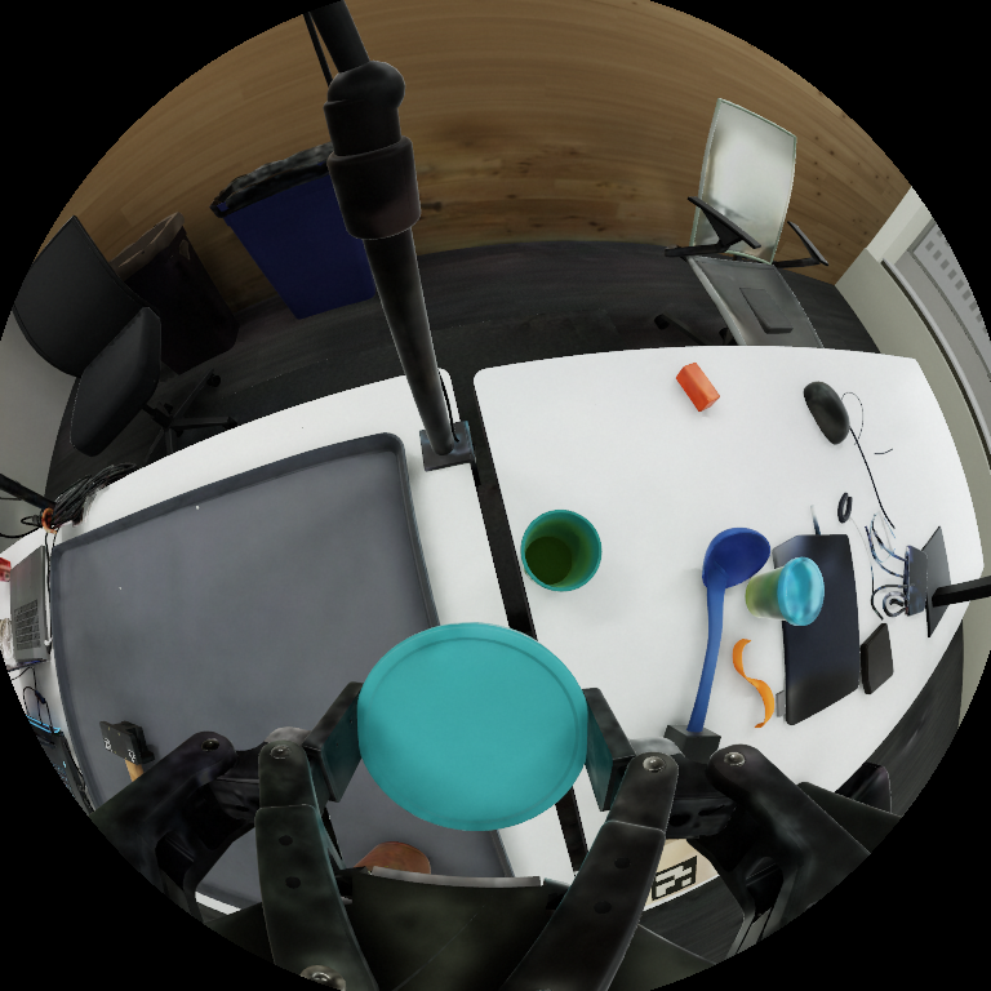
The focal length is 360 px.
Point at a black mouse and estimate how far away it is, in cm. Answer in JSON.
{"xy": [829, 412], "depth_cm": 38.5}
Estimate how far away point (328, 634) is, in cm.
31.2
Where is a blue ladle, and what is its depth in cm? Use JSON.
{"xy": [734, 559], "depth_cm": 33.0}
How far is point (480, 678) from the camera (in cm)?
9.4
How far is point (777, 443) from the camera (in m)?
0.40
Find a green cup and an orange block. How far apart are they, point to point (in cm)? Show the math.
Green cup: at (550, 556), depth ≈ 34.8 cm
Orange block: at (700, 386), depth ≈ 38.5 cm
Gap in the image plane ≈ 28.4 cm
Depth gap = 38.5 - 34.8 = 3.7 cm
Straight-line distance = sqrt(gap in the image plane^2 + depth gap^2) = sqrt(28.4^2 + 3.7^2) = 28.6 cm
